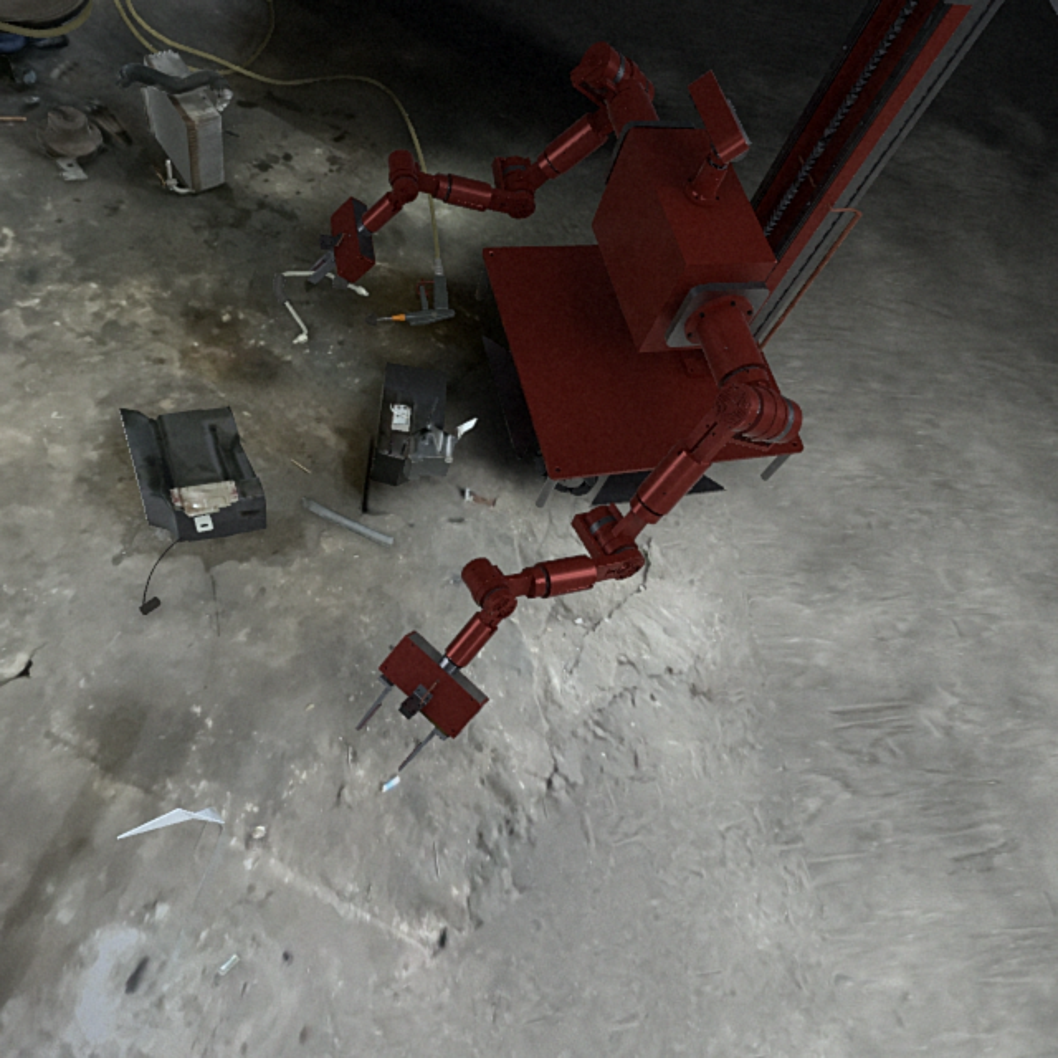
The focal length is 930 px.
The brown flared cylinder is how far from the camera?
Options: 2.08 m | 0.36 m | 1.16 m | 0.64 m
2.08 m
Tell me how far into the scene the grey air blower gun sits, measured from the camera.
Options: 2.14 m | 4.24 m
2.14 m
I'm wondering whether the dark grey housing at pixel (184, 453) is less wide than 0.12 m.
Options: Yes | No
No
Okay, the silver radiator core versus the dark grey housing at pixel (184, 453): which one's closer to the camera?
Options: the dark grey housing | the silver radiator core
the dark grey housing
